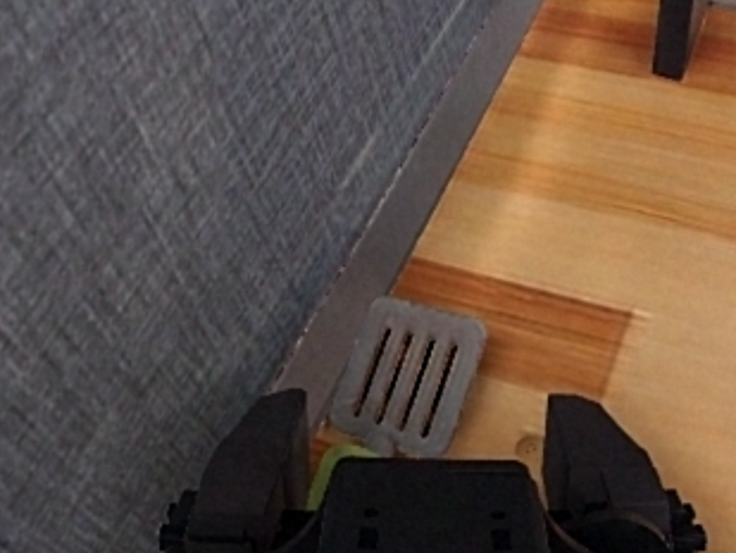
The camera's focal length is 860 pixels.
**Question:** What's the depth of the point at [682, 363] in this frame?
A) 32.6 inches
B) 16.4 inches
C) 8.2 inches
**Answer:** C)

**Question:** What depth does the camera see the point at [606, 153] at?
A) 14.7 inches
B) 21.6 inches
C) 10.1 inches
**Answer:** C)

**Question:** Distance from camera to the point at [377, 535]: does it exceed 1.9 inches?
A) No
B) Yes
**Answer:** B)

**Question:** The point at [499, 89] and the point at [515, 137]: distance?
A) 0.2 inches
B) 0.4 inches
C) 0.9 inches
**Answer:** C)

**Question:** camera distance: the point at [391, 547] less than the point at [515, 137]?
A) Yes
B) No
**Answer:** A)

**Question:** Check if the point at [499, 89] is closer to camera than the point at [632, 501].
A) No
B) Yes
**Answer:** A)

